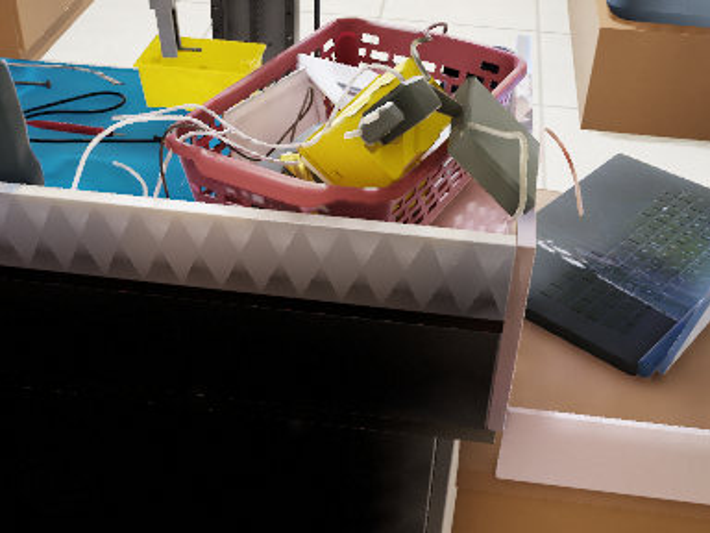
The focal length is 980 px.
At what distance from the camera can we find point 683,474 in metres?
0.759

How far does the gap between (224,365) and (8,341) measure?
6.85 inches

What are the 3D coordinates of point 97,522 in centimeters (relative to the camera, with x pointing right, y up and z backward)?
(-23.6, -23.4, -89.3)

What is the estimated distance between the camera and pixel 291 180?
66.5cm

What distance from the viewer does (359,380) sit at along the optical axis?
743 mm

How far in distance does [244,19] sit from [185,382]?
96.5 cm

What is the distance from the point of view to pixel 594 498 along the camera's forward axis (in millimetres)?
798

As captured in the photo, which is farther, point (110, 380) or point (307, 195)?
point (110, 380)

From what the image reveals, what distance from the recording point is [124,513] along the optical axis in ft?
2.885

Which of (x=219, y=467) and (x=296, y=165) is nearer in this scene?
(x=296, y=165)

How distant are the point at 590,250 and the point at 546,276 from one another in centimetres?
7.2

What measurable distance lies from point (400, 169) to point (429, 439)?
228 mm

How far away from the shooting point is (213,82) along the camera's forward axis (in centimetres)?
89.0

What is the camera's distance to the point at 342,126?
2.167 feet

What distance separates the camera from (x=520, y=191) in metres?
0.640

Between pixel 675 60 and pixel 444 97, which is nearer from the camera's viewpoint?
pixel 444 97

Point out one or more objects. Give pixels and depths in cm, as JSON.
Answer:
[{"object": "open black laptop", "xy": [657, 256], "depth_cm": 101.9}, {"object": "dark grey plug adapter", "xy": [389, 113], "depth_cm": 61.4}]

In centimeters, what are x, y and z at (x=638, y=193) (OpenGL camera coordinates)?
(32.5, 8.4, -111.7)
